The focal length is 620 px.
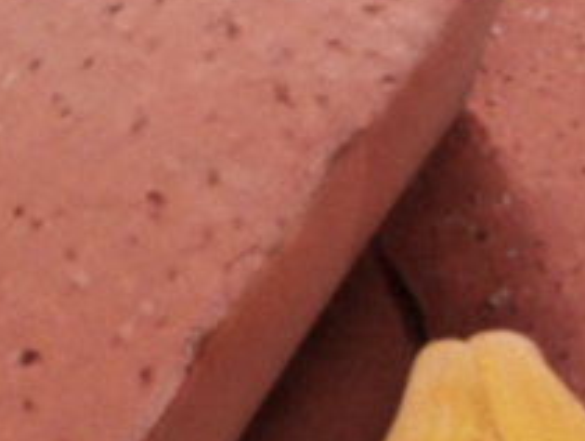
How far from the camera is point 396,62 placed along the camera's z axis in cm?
6.3

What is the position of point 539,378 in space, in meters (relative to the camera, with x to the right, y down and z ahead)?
(0.023, 0.014, 0.053)

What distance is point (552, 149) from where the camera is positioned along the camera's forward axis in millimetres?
112

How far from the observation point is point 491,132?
11.4 cm

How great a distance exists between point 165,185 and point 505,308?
0.068 m

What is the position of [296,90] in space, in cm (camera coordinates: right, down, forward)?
(0.0, -1.3, 6.3)

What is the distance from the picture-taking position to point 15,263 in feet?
0.193

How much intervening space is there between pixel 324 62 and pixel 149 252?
26 millimetres

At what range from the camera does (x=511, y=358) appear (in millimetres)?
58

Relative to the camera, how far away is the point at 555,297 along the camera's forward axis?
0.337 feet

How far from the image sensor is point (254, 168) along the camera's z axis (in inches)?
2.35

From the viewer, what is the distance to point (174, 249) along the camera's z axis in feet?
0.189

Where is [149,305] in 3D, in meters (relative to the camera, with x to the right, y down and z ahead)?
(-0.013, 0.008, 0.056)

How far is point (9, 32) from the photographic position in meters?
0.069

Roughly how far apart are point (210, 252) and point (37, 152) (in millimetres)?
23
